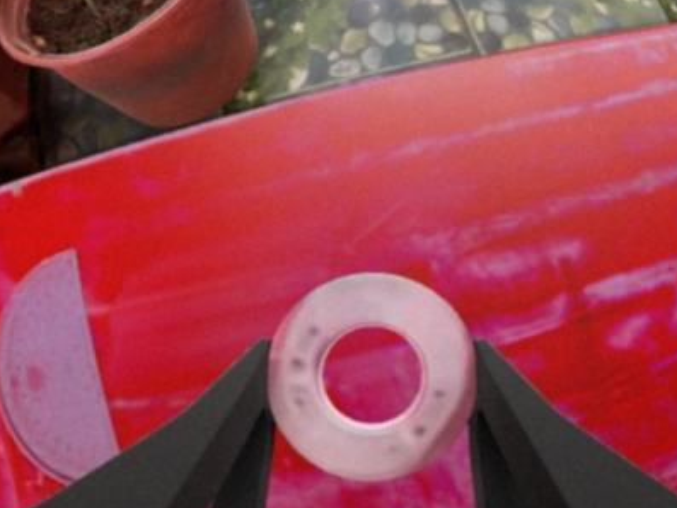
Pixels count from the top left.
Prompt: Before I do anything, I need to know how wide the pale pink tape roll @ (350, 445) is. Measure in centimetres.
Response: about 4.1 centimetres

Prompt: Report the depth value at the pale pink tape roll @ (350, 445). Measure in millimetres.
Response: about 96 millimetres

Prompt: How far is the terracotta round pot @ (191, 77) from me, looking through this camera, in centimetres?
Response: about 65.3 centimetres

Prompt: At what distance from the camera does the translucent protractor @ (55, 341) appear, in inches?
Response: about 7.8 inches

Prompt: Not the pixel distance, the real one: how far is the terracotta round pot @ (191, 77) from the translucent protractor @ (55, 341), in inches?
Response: about 20.0 inches

